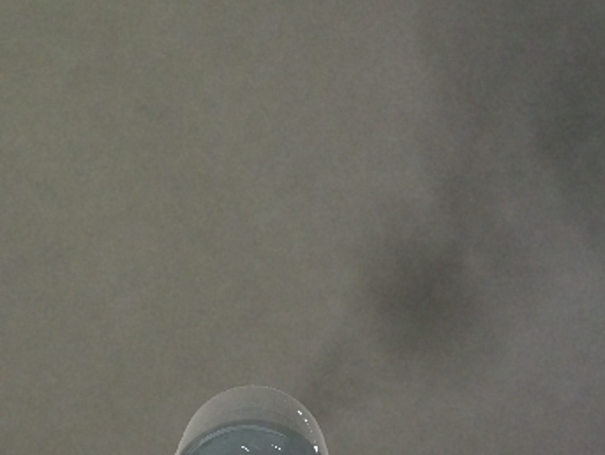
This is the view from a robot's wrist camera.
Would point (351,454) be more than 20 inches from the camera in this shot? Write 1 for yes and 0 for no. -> 0
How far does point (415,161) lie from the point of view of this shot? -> approx. 11.4 inches
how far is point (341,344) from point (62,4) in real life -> approx. 6.7 inches
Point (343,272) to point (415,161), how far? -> approx. 2.0 inches
